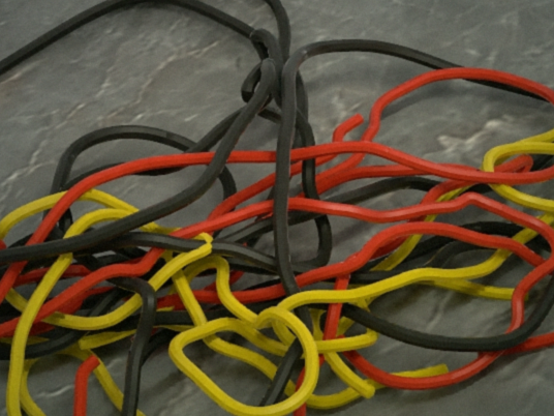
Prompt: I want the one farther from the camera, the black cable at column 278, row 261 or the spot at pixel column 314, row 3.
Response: spot at pixel column 314, row 3

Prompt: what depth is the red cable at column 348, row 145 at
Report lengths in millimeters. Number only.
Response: 541

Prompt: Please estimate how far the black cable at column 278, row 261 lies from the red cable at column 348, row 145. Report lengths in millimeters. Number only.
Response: 36

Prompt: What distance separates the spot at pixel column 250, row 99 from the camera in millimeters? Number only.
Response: 549

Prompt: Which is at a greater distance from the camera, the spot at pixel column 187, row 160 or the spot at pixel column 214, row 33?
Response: spot at pixel column 214, row 33

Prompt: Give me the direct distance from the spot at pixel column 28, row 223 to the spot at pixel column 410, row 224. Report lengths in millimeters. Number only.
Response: 104

